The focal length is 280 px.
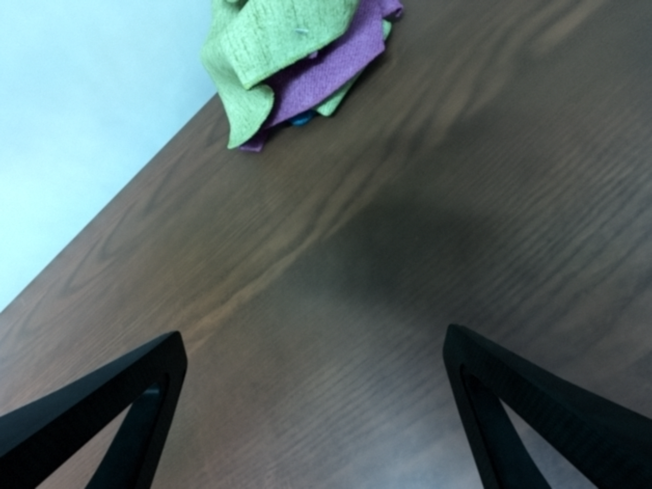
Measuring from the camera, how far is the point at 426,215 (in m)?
0.217

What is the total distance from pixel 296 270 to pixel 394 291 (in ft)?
0.300

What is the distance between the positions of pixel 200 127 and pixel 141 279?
0.785 ft

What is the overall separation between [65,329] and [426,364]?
1.608 ft

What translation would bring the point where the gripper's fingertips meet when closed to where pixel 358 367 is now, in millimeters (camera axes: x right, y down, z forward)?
(28, 56, 108)

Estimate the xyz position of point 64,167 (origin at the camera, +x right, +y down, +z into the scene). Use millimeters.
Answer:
(-391, -115, 414)

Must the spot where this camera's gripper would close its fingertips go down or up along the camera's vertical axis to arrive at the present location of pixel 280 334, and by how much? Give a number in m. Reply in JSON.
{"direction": "down", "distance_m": 0.044}

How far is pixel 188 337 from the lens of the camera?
285 mm

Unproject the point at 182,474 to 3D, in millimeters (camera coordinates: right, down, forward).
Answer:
(-121, 195, 234)

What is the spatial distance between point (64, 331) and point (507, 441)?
1.755 ft

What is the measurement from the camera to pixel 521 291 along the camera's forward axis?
0.568 ft

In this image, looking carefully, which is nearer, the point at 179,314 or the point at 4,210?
the point at 179,314

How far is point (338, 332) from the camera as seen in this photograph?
21.6cm

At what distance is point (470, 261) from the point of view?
192mm

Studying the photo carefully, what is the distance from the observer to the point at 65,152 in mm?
401

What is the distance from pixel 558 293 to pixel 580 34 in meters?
0.204

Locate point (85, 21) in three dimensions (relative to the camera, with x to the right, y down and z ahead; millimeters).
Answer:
(-282, -261, 324)

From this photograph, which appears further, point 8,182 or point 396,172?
point 8,182

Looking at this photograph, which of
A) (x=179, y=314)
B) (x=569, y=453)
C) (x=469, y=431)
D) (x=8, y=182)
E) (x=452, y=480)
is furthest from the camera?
(x=8, y=182)

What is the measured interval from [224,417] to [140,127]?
42.7 centimetres

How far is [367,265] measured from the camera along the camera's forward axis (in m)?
0.225

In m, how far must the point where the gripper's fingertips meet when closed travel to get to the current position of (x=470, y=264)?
0.145

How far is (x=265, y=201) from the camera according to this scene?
304mm

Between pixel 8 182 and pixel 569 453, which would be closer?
pixel 569 453

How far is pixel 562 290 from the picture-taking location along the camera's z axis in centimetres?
16.4

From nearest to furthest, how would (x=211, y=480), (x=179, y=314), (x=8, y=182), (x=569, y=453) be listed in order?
(x=569, y=453), (x=211, y=480), (x=179, y=314), (x=8, y=182)

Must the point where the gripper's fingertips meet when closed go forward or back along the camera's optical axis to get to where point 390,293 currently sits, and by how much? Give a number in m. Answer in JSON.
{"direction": "forward", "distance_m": 0.117}
